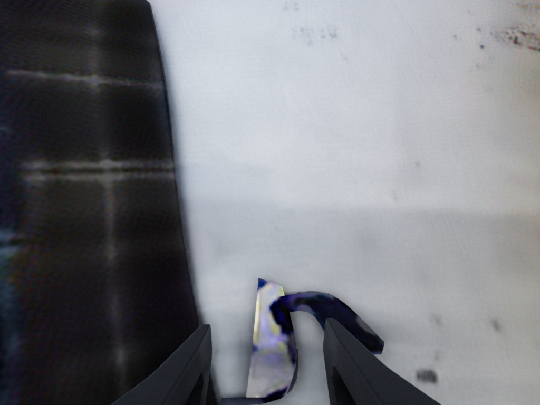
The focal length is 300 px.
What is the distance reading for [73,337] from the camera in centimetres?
10.1

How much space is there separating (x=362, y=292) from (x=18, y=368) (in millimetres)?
126

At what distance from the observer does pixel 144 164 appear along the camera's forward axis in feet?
0.44

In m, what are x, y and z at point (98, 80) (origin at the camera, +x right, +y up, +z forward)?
(-0.081, 0.057, 0.140)

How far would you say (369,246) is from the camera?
13.8 centimetres

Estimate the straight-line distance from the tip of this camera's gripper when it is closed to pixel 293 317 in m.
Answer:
0.03

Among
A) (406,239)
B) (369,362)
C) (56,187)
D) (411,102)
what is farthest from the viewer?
(411,102)

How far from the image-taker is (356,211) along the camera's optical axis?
14.4 centimetres

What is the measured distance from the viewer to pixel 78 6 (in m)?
0.16

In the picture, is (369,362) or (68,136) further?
(68,136)

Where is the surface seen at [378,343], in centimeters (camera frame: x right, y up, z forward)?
(4.4, -5.8, 12.2)

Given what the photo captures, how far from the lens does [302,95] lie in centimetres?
16.5

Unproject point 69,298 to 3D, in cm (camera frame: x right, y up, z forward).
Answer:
(-7.1, -3.4, 10.5)

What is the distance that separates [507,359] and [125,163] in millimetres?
182

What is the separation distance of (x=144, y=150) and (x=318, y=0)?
145mm

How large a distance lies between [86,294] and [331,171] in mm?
117

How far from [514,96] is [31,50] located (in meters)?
0.25

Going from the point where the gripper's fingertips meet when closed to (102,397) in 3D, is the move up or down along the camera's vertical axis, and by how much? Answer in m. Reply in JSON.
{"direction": "down", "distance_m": 0.018}

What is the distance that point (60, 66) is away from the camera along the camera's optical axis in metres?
0.14

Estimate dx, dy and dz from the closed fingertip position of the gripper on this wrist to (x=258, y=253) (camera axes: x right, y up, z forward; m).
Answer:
(-0.004, 0.024, 0.031)

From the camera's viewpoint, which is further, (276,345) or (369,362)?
(276,345)

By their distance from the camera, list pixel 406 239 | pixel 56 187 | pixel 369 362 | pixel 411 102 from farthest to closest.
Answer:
pixel 411 102 → pixel 406 239 → pixel 56 187 → pixel 369 362

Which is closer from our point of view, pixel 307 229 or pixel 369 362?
pixel 369 362

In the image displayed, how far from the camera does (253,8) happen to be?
7.32 inches

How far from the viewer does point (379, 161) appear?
152mm

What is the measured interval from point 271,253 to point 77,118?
0.10 meters

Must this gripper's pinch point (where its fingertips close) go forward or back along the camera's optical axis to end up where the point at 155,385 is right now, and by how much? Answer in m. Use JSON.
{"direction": "back", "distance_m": 0.040}
